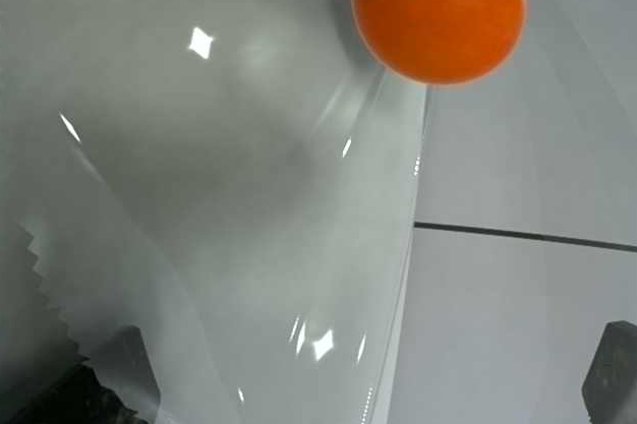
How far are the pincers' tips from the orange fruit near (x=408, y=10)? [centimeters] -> The orange fruit near (x=408, y=10) is 12.1 cm away.
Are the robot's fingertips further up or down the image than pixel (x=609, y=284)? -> In the image, the robot's fingertips appear further down.
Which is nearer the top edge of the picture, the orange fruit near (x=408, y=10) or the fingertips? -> The orange fruit near (x=408, y=10) is closer to the top edge than the fingertips.
